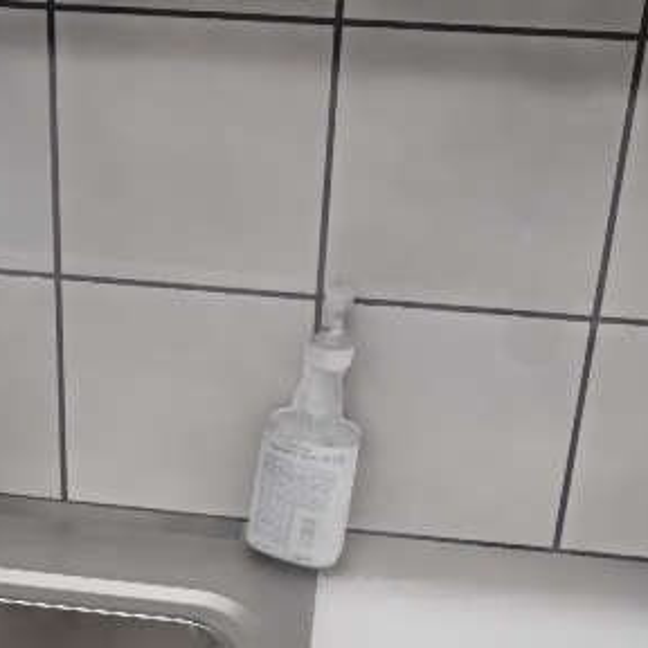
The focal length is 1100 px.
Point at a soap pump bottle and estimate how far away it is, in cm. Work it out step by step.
Location: (309, 428)
Edges: (258, 457), (352, 473)
Apparent size = sqrt((352 - 258)^2 + (473 - 457)^2) = 95 px
Actual size ≈ 7.2 cm
Depth = focal length * actual size / apparent size = 1100 * 7.2 / 95 = 83.4 cm
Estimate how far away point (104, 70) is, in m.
0.779
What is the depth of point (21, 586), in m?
0.816
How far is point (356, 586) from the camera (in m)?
0.829
